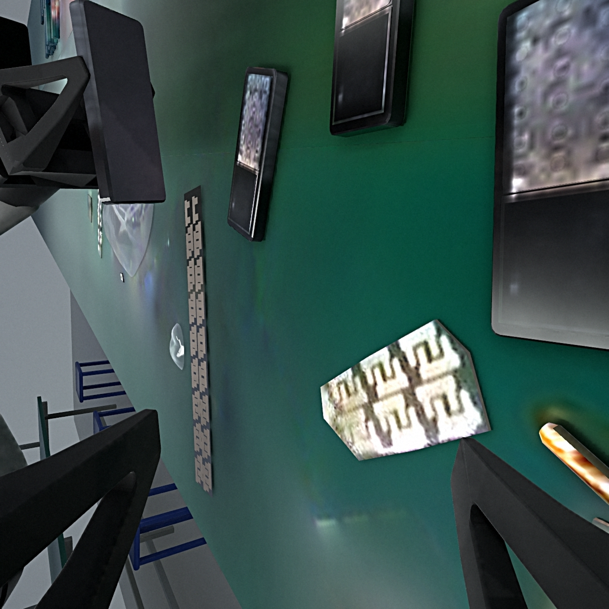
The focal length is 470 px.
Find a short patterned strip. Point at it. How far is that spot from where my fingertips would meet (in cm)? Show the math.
Where the fingertips would meet: at (305, 443), depth: about 11.4 cm
Short patterned strip: at (424, 381), depth: about 23.3 cm
Ahead = object depth - fingertip depth = 23.3 - 11.4 = 11.9 cm
Right of the fingertips: about 5.9 cm
Down from the fingertips: about 0.4 cm
Straight-line distance = sqrt(ahead^2 + right^2 + down^2) = sqrt(11.9^2 + 5.9^2 + 0.4^2) = 13.3 cm
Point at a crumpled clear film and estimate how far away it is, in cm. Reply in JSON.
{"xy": [124, 242], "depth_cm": 72.9}
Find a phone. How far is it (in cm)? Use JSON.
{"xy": [96, 31], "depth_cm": 29.8}
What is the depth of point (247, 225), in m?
0.373
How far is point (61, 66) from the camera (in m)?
0.299
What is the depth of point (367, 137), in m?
0.265
